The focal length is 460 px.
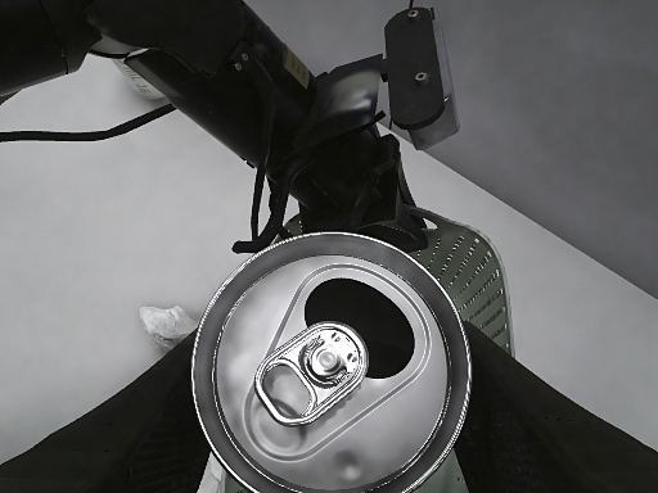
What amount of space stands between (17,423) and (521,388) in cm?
47.0

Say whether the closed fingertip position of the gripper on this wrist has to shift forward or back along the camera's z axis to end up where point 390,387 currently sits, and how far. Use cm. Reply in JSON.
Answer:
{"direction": "back", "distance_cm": 2.9}

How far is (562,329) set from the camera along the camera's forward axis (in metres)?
0.431

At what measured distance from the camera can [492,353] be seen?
0.308ft

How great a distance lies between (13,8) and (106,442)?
148 mm

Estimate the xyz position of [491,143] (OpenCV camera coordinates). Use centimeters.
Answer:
(15.5, -9.9, 44.0)

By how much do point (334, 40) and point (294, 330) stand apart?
1.494 feet

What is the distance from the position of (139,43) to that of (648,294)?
0.482m

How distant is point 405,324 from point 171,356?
61mm

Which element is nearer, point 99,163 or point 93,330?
point 93,330

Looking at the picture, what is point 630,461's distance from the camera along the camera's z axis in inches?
2.39

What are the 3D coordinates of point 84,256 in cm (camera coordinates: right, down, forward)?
(-25.3, 1.0, 47.6)

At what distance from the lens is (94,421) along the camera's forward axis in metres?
0.074

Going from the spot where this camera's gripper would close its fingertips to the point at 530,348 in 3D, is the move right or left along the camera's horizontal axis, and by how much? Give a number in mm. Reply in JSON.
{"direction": "right", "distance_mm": 185}

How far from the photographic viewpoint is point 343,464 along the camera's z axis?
0.084 metres

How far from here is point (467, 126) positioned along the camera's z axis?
1.463 ft

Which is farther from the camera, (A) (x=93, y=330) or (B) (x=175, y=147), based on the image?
(B) (x=175, y=147)

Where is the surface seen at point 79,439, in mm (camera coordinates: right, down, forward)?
(-38, 29, 69)

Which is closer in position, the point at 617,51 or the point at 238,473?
the point at 238,473

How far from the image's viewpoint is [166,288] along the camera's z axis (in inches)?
18.06

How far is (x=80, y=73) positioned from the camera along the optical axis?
584 millimetres

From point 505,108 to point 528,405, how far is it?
0.373 m

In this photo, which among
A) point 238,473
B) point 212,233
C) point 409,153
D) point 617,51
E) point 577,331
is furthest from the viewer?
point 409,153

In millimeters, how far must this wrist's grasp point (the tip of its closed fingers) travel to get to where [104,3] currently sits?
141

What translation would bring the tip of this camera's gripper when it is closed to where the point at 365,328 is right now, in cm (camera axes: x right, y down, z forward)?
(1.1, 0.1, 3.9)

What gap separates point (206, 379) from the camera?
90 millimetres

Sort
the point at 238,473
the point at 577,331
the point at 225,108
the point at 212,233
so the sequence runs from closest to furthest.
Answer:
the point at 238,473, the point at 225,108, the point at 577,331, the point at 212,233
